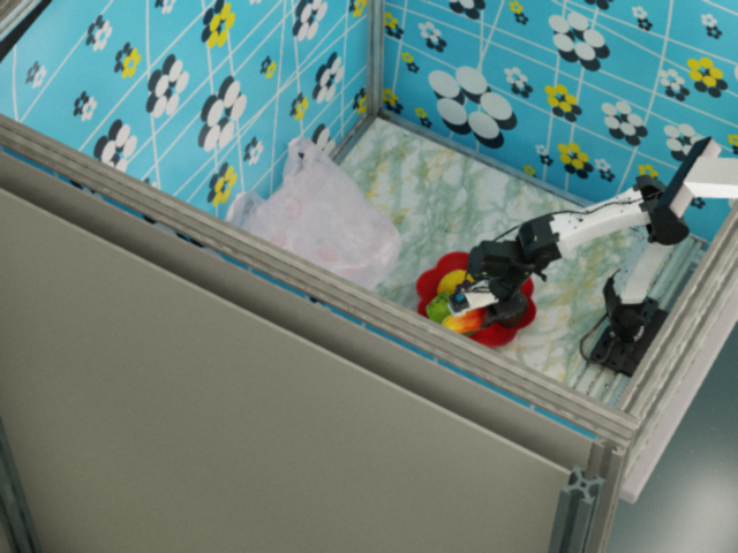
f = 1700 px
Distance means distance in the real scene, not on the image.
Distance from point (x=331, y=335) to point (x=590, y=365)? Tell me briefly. It's about 1.39 m.
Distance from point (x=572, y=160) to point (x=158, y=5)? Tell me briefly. It's about 1.19 m.
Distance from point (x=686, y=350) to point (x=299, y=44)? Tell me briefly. It's about 1.39 m.
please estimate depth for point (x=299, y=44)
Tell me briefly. It's about 3.45 m away.
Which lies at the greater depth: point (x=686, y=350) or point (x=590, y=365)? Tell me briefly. Looks like point (x=590, y=365).
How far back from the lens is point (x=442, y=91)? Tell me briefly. Around 3.80 m.
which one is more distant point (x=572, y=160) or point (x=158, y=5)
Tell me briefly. My answer is point (x=572, y=160).
